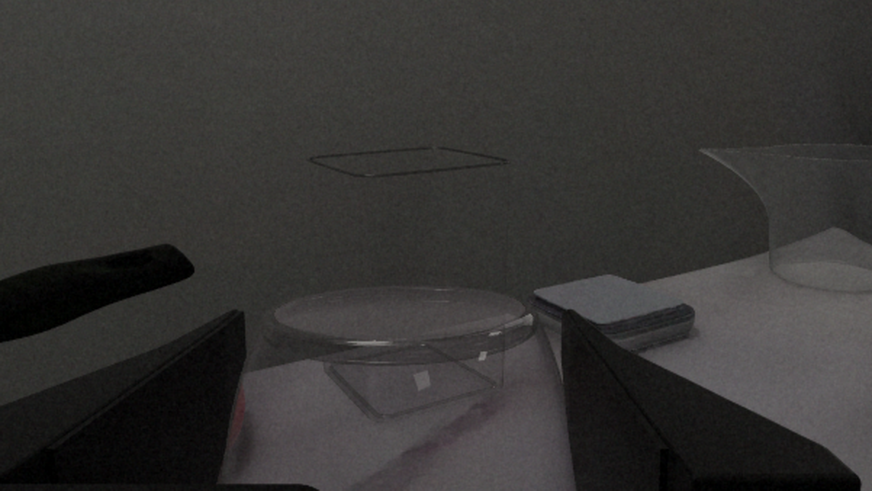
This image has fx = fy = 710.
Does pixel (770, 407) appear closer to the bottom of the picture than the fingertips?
Yes.
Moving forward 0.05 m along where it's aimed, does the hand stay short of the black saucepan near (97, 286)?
Yes.
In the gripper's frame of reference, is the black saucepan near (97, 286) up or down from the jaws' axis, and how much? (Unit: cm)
You'd move 1.3 cm down.
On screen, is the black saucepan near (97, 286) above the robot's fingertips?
Yes.
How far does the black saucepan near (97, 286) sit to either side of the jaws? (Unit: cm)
I'd say 12.5 cm to the left.
